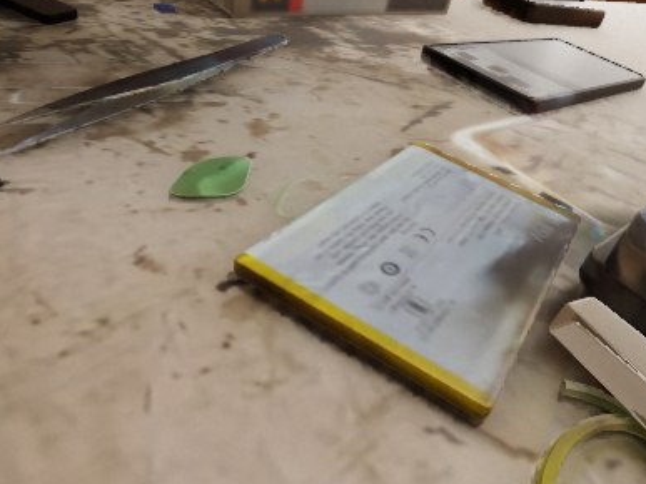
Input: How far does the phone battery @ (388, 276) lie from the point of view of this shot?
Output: ~113 mm
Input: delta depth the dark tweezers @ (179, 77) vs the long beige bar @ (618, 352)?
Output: ~94 mm
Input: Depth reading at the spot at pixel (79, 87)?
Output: ~179 mm
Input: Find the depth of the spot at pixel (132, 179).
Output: ~141 mm
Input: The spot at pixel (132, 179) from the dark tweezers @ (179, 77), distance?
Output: ~60 mm
